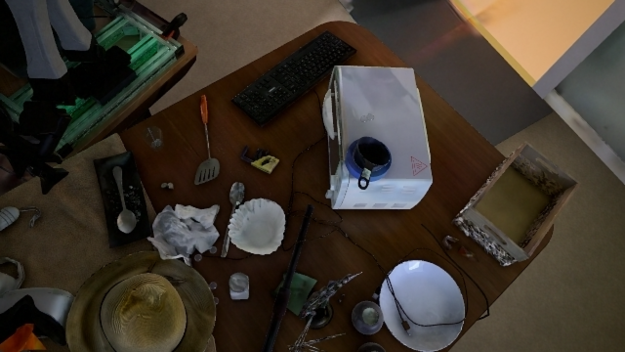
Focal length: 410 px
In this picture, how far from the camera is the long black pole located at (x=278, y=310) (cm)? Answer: About 97.0 cm.
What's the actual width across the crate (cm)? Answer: 21.3 cm or so.
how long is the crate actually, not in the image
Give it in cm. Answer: About 31.7 cm.
